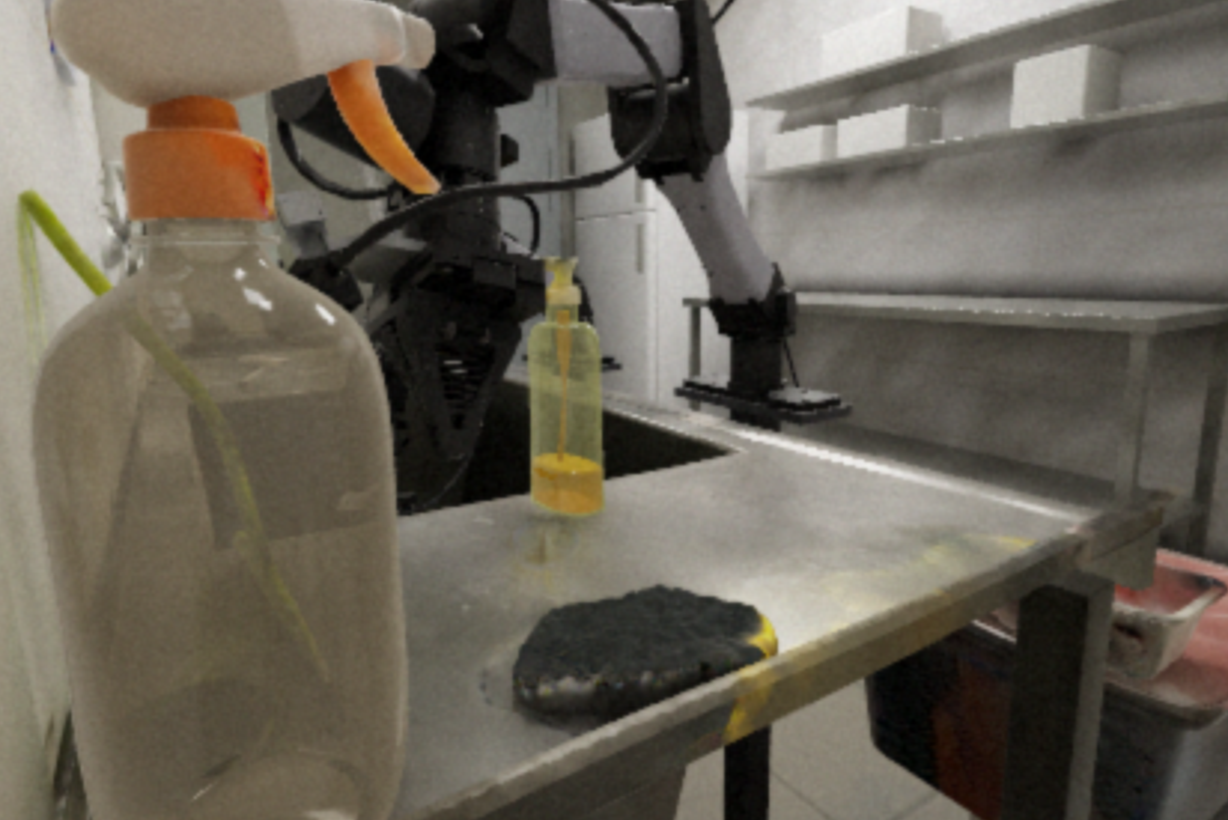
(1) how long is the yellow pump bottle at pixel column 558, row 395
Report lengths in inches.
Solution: It's about 5.7 in long.
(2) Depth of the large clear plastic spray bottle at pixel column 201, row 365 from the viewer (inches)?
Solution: The large clear plastic spray bottle at pixel column 201, row 365 sits about 5.9 in away.
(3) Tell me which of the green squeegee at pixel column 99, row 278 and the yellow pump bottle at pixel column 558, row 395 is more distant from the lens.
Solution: Farther: the yellow pump bottle
